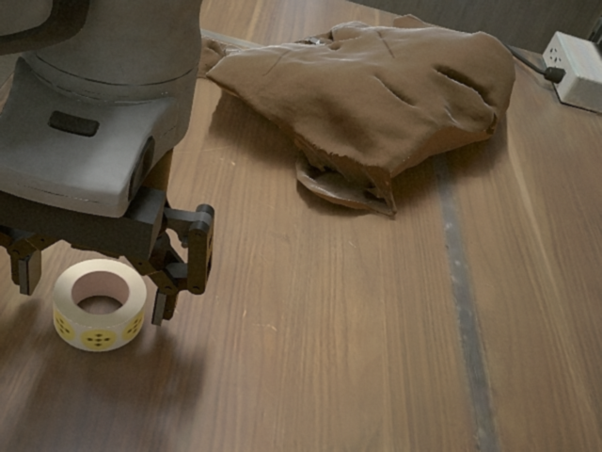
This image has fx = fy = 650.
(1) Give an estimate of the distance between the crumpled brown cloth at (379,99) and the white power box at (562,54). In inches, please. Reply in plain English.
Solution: I get 18.5 inches.
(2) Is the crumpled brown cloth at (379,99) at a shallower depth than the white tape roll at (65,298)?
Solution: No
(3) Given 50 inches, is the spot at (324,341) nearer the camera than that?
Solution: Yes
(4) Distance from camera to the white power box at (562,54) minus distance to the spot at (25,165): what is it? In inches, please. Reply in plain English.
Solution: The gap is 26.2 inches.
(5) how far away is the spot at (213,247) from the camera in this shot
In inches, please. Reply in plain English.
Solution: Close to 21.9 inches.
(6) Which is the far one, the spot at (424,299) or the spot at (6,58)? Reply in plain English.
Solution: The spot at (6,58), I'd say.
